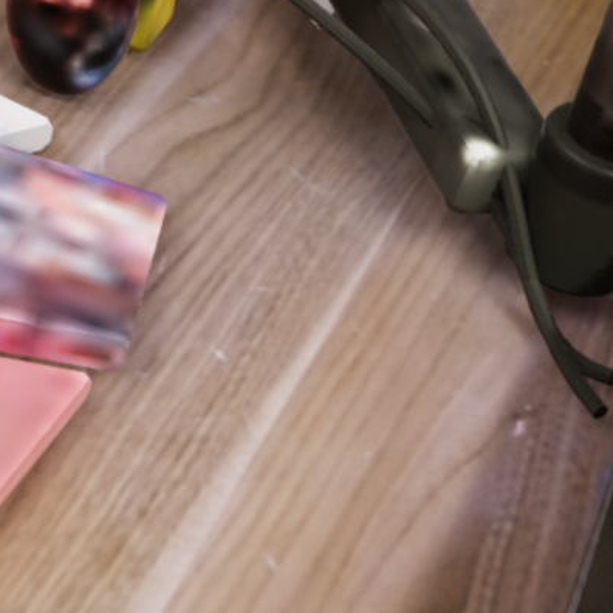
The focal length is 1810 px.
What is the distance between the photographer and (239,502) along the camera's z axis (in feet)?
1.836

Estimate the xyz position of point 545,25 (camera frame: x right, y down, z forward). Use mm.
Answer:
(109, -128, 829)

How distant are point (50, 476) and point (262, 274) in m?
0.131

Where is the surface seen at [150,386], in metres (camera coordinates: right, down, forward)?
(-0.050, 0.026, 0.587)

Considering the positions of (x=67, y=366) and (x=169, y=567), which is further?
(x=67, y=366)

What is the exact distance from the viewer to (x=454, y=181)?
0.651 m

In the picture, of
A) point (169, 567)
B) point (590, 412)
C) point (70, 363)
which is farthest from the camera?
point (590, 412)

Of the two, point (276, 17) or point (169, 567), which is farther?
point (276, 17)

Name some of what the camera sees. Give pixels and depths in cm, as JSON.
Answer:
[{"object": "dark red ellipsoid", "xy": [73, 47], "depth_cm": 66.6}, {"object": "mottled square block", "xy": [70, 246], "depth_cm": 60.5}]

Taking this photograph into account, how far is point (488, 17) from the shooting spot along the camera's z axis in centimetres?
82.1

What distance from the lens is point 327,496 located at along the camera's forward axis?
0.571m

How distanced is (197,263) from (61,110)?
0.306 ft

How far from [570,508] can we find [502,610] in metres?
0.056

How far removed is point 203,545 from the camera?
1.780 feet

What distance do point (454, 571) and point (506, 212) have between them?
15.2cm

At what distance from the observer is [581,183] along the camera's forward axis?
0.633 meters

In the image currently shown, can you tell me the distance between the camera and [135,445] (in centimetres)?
56.6

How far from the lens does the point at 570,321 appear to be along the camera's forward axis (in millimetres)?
671
